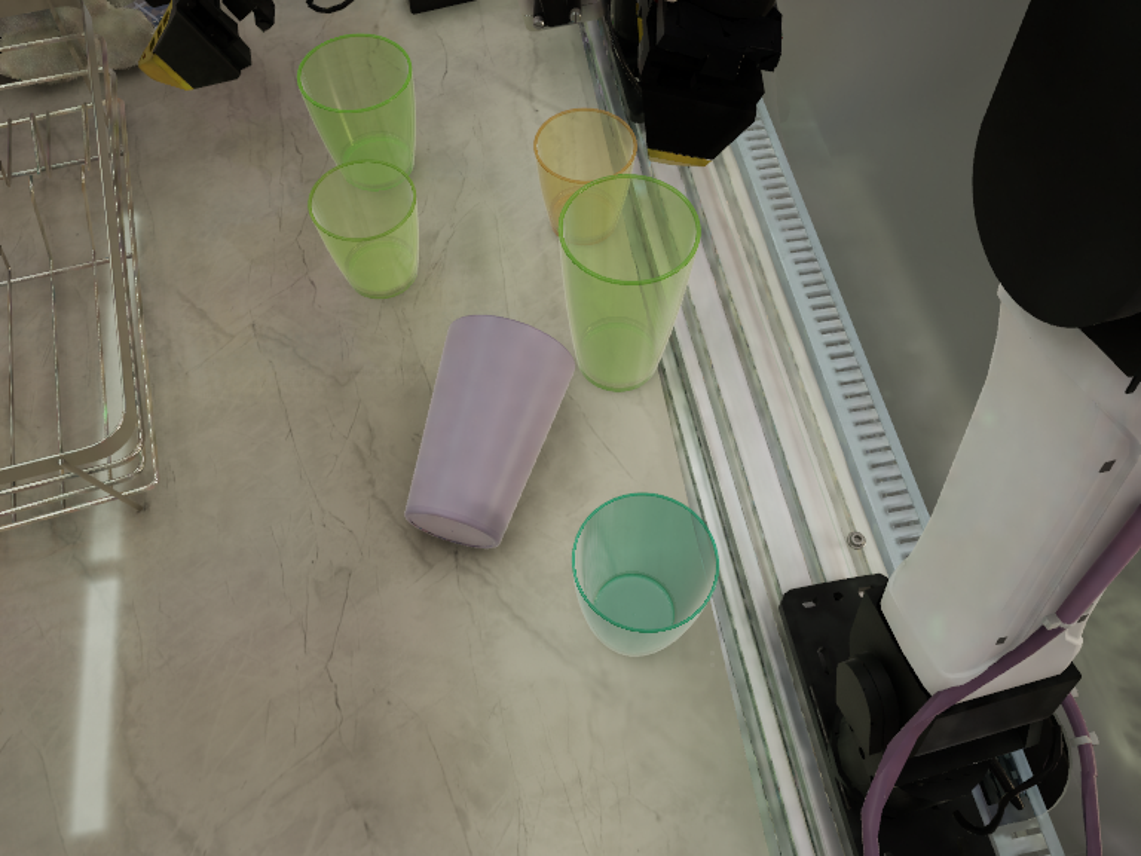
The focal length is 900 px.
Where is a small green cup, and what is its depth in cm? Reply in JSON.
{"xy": [379, 242], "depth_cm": 60.0}
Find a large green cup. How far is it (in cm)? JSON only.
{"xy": [615, 290], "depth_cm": 50.8}
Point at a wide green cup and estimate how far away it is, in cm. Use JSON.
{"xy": [378, 113], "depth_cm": 63.9}
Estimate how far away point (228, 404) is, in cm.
62.4
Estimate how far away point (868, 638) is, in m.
0.409
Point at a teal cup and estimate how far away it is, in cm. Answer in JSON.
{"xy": [636, 540], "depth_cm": 53.1}
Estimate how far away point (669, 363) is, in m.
0.665
